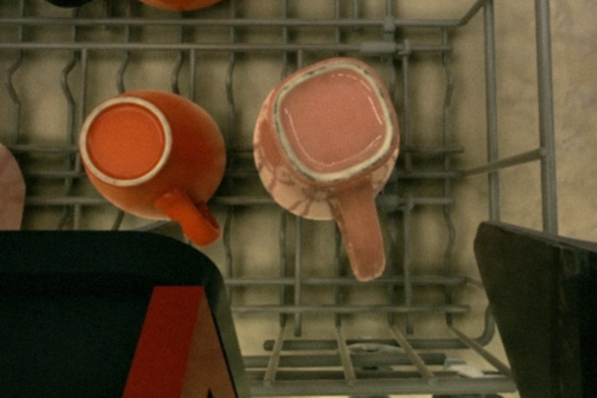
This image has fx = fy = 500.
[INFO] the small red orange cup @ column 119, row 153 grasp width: 7.0 centimeters.
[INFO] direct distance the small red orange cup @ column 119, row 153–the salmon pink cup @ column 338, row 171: 9.7 centimeters.
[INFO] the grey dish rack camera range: 21.0 centimeters.
